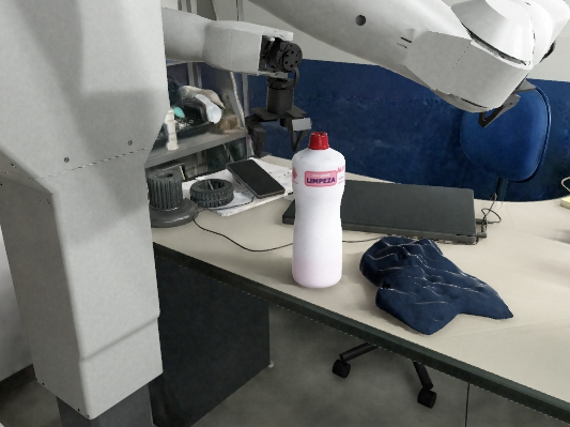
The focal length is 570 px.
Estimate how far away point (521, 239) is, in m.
1.105
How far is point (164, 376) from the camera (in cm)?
151.7
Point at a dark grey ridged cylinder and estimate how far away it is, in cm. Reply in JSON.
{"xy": [167, 202], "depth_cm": 119.1}
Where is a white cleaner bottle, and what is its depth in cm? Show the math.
Position in the image: (310, 230)
Edge pixels: (318, 151), (318, 287)
Size in the image = 287 - 151 = 136 px
True size ≈ 22.5 cm
Depth = focal length * true size / size in the image = 570 * 22.5 / 136 = 94.3 cm
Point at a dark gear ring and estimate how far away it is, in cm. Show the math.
Position in the image: (199, 198)
Edge pixels: (190, 193), (232, 193)
Size in the image = 232 - 190 = 42 px
True size ≈ 9.4 cm
Depth = focal length * true size / size in the image = 570 * 9.4 / 42 = 127.6 cm
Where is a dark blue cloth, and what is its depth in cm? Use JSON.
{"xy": [390, 267], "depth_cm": 92.2}
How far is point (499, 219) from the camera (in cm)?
119.3
